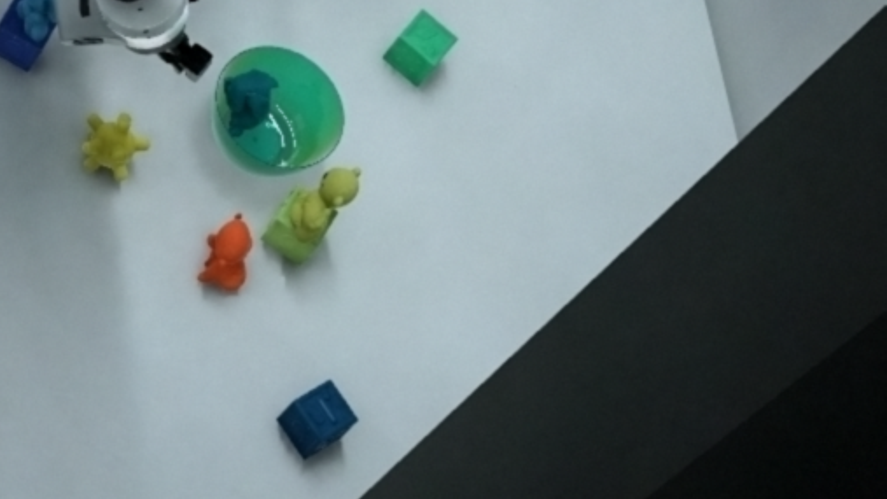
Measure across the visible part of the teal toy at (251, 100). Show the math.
Physical size ≈ 6.2 cm
Opposite edges: (249, 72), (254, 127)
Size in pixels = √((254 − 249)² + (127 − 72)²) = 55 px
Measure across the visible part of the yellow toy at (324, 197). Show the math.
Physical size ≈ 8.8 cm
Opposite edges: (295, 228), (351, 169)
Size in pixels = √((351 − 295)² + (228 − 169)²) = 81 px
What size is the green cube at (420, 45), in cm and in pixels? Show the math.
Physical size ≈ 7.6 cm
Opposite edges: (399, 72), (440, 22)
Size in pixels = √((440 − 399)² + (72 − 22)²) = 65 px
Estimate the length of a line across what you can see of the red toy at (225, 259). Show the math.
Physical size ≈ 8.2 cm
Opposite edges: (220, 285), (237, 213)
Size in pixels = √((237 − 220)² + (285 − 213)²) = 74 px
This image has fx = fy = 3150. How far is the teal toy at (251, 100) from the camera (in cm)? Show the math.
Depth = focal length × physical size / size in pixels = 3150 × 6.2 / 55 = 355.1 cm
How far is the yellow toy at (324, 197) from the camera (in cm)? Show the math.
Depth = focal length × physical size / size in pixels = 3150 × 8.8 / 81 = 342.2 cm
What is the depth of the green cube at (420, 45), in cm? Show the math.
Depth = focal length × physical size / size in pixels = 3150 × 7.6 / 65 = 368.3 cm
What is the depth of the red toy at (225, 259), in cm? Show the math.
Depth = focal length × physical size / size in pixels = 3150 × 8.2 / 74 = 349.1 cm
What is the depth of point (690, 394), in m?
1.401
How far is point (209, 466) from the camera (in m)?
3.327
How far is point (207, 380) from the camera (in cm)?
337.2
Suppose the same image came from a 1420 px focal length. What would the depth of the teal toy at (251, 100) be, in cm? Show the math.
Depth = focal length × physical size / size in pixels = 1420 × 6.2 / 55 = 160.1 cm
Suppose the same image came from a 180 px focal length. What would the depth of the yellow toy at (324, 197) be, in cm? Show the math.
Depth = focal length × physical size / size in pixels = 180 × 8.8 / 81 = 19.6 cm
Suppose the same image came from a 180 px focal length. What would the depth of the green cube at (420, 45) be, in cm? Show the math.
Depth = focal length × physical size / size in pixels = 180 × 7.6 / 65 = 21.0 cm
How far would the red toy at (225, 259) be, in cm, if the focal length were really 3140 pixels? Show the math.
Depth = focal length × physical size / size in pixels = 3140 × 8.2 / 74 = 347.9 cm
